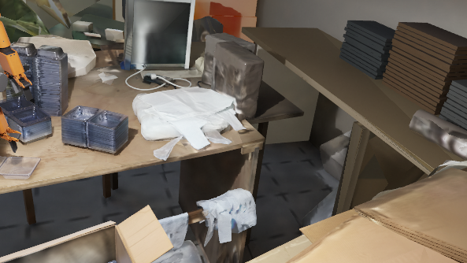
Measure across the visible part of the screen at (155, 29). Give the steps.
True size ~ 36.0 cm
Edges: (124, 28), (192, 31)
Size in pixels = sqrt((192 - 124)**2 + (31 - 28)**2) = 68 px
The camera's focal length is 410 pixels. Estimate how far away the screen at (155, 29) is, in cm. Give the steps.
Distance = focal length * true size / size in pixels = 410 * 36.0 / 68 = 217.1 cm
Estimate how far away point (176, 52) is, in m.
2.367
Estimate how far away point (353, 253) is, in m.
0.979
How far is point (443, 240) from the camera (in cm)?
101.7
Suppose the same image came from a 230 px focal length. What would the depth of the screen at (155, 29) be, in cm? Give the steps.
Distance = focal length * true size / size in pixels = 230 * 36.0 / 68 = 121.8 cm
